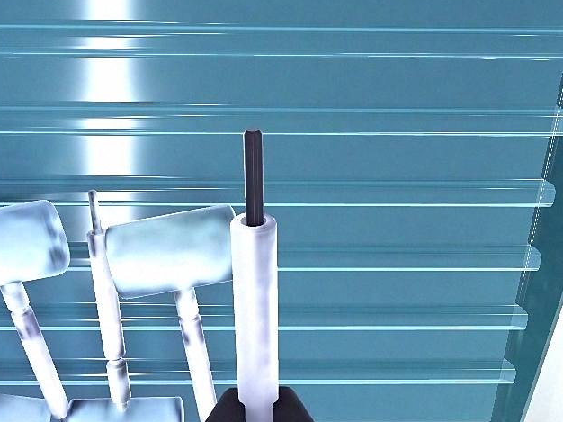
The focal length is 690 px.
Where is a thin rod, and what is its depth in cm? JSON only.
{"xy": [254, 143], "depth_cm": 8.1}
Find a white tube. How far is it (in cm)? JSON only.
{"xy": [254, 390], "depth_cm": 9.7}
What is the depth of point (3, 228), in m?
0.172
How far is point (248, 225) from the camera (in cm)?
8.7
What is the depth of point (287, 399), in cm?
10.0
